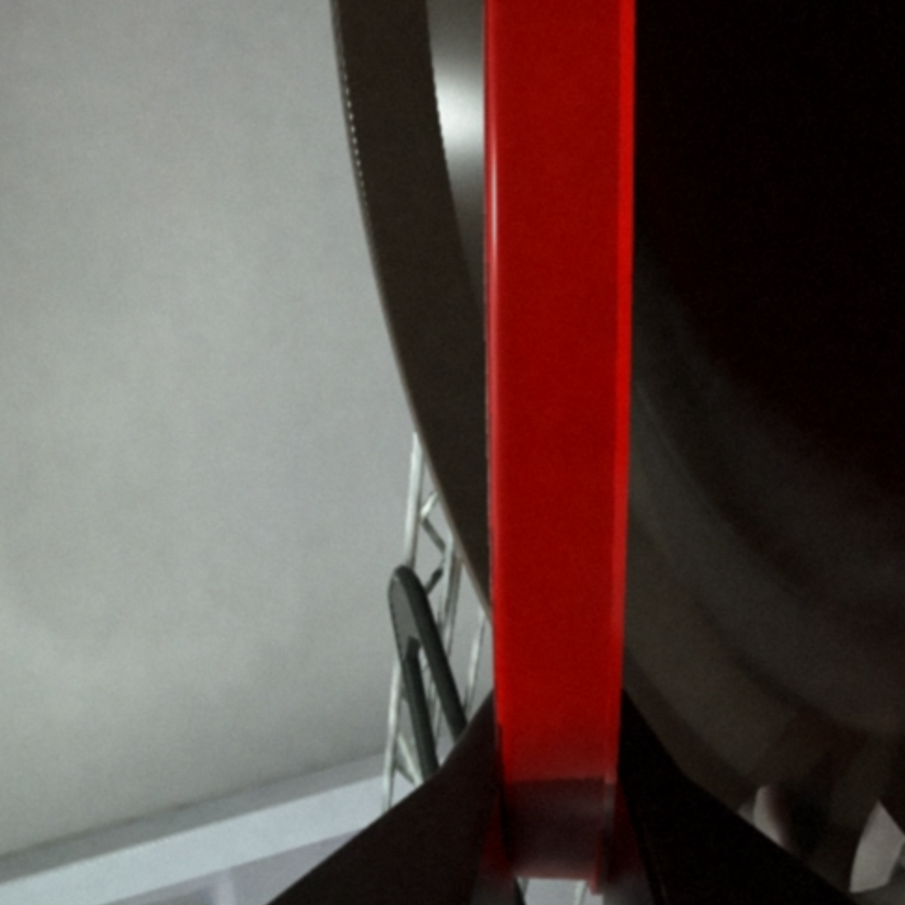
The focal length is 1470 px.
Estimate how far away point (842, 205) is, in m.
0.224
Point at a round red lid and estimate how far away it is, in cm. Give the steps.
Pixel: (581, 475)
Endpoints: (486, 370), (631, 370)
Size in pixels = 631 - 486 = 145 px
True size ≈ 1.1 cm
Depth = focal length * true size / size in pixels = 1470 * 1.1 / 145 = 11.2 cm
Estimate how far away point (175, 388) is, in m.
0.769
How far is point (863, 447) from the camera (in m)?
0.232
